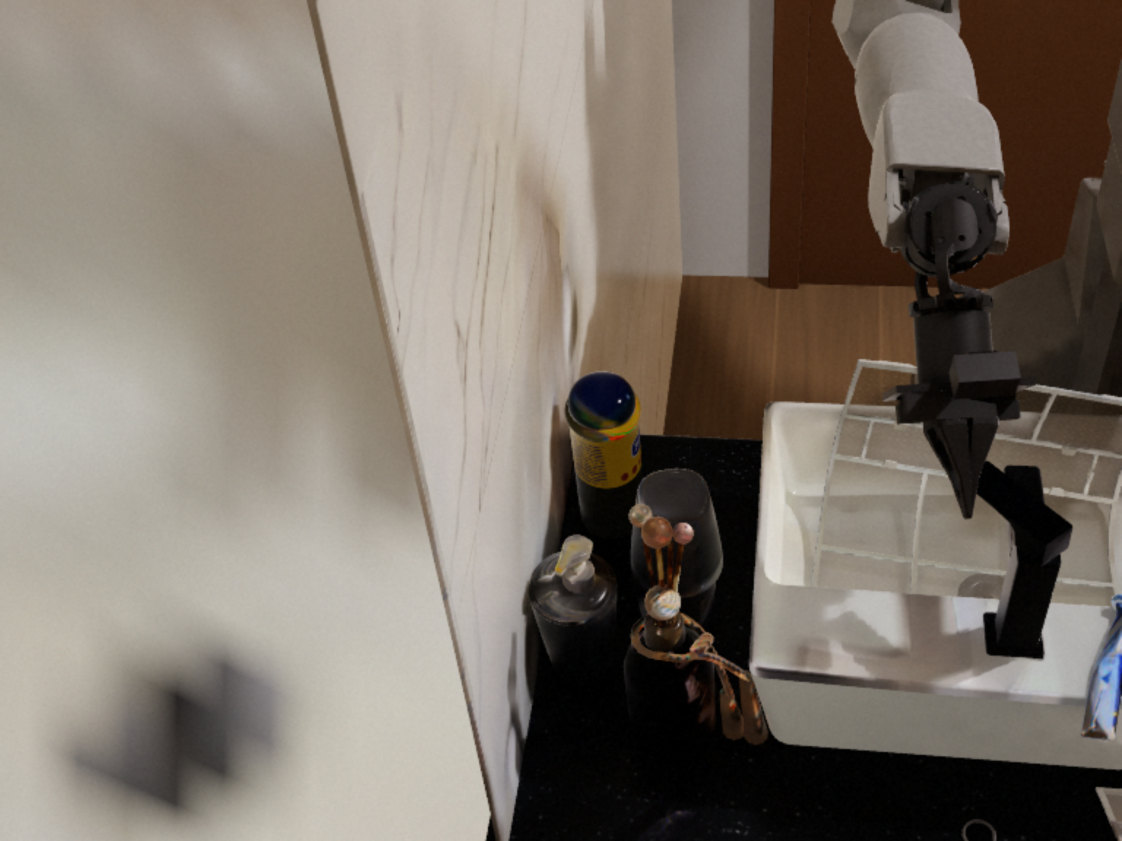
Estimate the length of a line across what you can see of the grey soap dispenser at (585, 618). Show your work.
Actual span ≈ 7.3 cm
Edge pixels: (536, 618), (616, 618)
Span in pixels = 616 - 536 = 80 px
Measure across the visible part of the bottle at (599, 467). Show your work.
Actual span ≈ 6.4 cm
Edge pixels: (575, 470), (641, 464)
Span in pixels = sqrt((641 - 575)^2 + (470 - 464)^2) = 66 px
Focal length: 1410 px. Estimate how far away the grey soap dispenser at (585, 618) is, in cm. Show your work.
Depth = focal length * actual span / span in pixels = 1410 * 7.3 / 80 = 128.7 cm
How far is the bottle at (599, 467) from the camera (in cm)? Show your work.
Depth = focal length * actual span / span in pixels = 1410 * 6.4 / 66 = 136.7 cm
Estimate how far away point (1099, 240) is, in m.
1.945
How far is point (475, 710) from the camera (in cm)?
104.1
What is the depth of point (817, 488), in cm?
141.4
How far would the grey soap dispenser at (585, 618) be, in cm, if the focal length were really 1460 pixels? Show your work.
Depth = focal length * actual span / span in pixels = 1460 * 7.3 / 80 = 133.2 cm
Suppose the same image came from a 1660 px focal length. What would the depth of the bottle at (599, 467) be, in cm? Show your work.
Depth = focal length * actual span / span in pixels = 1660 * 6.4 / 66 = 161.0 cm
